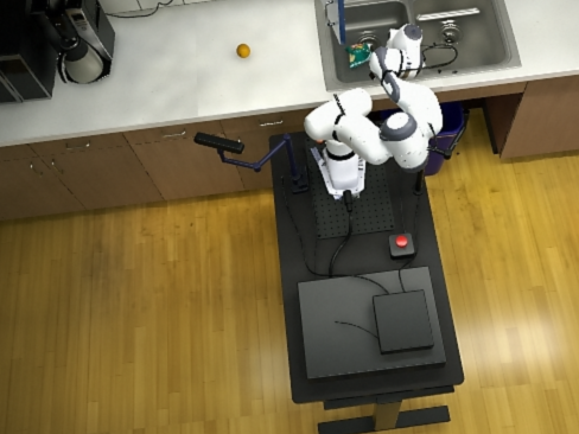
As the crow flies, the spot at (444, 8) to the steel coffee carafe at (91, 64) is 1.60 meters.
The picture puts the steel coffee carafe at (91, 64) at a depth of 2.91 meters.
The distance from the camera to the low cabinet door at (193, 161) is 3.24 meters.
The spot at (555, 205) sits 3.41 meters from the camera.
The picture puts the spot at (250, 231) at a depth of 3.54 meters.
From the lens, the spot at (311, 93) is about 2.83 meters away.
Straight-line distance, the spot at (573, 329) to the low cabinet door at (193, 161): 2.00 meters.
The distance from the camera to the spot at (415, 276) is 2.35 meters.
